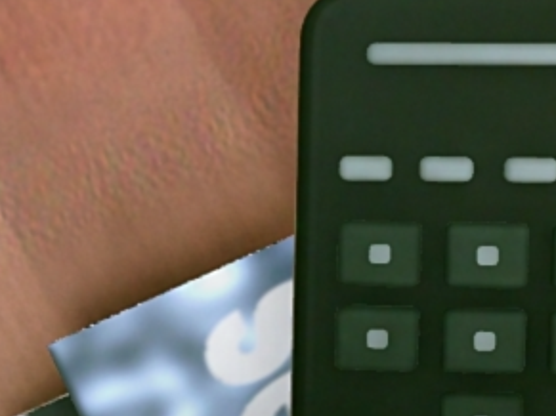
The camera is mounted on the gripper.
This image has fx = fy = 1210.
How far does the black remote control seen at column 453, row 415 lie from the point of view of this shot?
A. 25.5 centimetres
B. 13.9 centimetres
B
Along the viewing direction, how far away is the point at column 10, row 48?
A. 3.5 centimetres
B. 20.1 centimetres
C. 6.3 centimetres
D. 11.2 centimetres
B
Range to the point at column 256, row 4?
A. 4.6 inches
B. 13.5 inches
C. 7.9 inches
C
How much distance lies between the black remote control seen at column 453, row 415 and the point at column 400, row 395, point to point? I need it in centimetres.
0.6 centimetres
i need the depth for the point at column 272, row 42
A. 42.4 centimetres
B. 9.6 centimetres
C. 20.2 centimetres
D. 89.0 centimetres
C
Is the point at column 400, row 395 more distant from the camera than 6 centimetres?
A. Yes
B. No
A
